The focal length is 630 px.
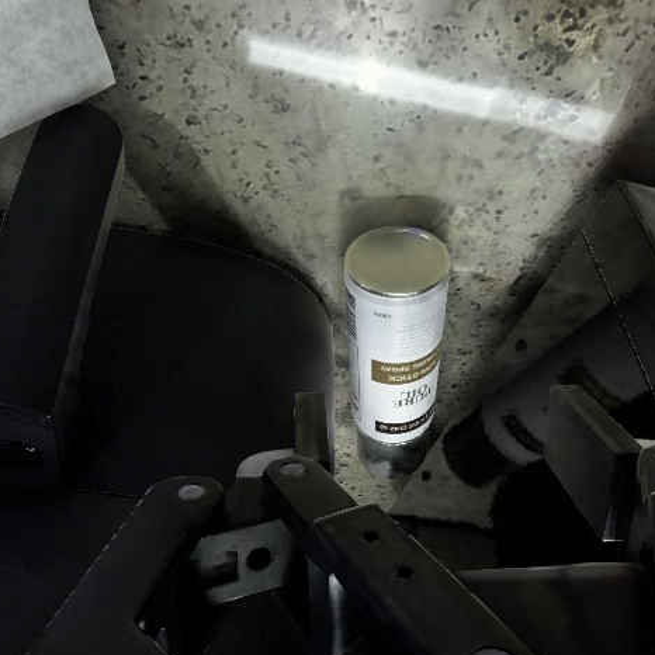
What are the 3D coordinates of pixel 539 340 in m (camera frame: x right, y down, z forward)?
(0.108, 0.007, 0.324)

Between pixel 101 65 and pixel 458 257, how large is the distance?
19.5cm

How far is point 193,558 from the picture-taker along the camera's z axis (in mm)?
109

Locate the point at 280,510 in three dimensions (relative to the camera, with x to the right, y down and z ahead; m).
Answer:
(-0.008, 0.032, 0.108)

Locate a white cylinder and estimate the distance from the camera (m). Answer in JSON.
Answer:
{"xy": [380, 315], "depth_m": 0.307}

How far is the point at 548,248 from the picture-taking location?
13.51 inches

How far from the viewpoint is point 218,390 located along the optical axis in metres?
0.265

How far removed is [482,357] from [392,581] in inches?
13.33

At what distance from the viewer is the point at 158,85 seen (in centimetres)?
27.6

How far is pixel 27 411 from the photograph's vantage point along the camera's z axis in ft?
0.606

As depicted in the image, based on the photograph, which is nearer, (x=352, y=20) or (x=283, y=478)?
(x=283, y=478)

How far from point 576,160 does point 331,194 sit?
117 millimetres

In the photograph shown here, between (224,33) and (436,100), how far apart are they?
0.306ft

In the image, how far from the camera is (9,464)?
0.670 feet

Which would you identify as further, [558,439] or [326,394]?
[326,394]

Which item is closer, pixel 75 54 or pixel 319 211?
pixel 75 54

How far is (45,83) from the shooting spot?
0.233 meters

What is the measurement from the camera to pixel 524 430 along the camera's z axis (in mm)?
322
